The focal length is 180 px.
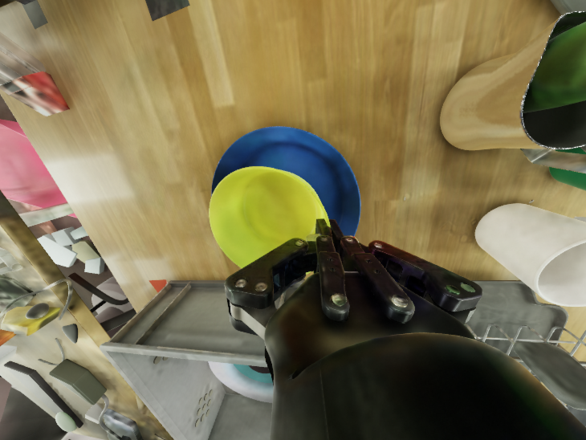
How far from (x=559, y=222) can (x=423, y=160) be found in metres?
0.121

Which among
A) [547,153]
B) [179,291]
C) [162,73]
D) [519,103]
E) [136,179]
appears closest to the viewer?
[519,103]

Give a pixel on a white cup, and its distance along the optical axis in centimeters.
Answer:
(555, 249), 14.3 centimeters

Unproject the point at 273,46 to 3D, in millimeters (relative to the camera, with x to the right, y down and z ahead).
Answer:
(-20, -177, 185)

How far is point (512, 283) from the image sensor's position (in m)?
0.224

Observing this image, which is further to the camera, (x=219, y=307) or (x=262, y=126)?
(x=219, y=307)

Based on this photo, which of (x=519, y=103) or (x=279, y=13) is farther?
(x=279, y=13)

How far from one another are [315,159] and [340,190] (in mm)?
47

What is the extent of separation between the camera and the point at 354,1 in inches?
6.38

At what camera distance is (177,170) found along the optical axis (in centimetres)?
26.1

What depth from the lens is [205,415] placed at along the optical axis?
42.2 cm

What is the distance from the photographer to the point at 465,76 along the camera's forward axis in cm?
16.0

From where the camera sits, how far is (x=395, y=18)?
0.162 m

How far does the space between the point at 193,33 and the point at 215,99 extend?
0.061 m

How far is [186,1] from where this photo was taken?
183 millimetres

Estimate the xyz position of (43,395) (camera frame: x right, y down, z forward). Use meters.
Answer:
(-0.948, 0.668, 0.729)

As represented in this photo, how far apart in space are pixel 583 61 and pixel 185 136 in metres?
0.318

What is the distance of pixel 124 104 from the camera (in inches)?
9.30
